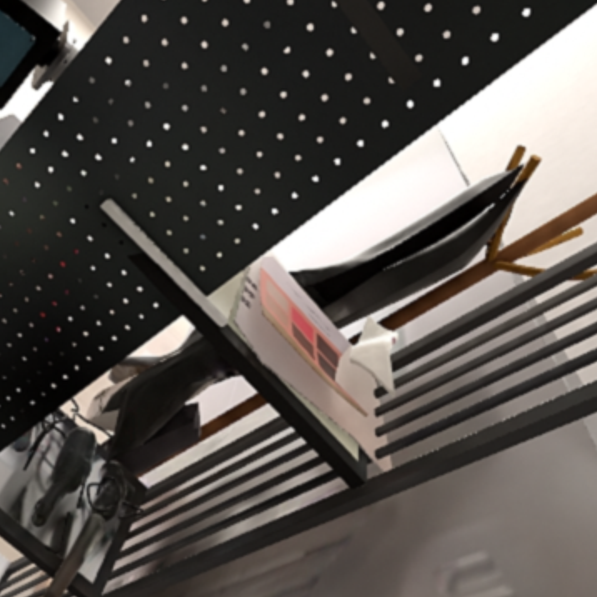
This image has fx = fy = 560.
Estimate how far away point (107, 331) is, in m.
0.759
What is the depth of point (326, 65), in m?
0.541
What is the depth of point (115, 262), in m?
0.702
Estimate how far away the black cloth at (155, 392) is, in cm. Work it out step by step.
Actual span ≈ 13.0 cm
Edges: (141, 372), (172, 416)
Apparent span = √((172 − 141)² + (416 − 372)²) = 54 px
Depth = focal length × actual span ÷ apparent span = 560 × 13.0 ÷ 54 = 134.8 cm
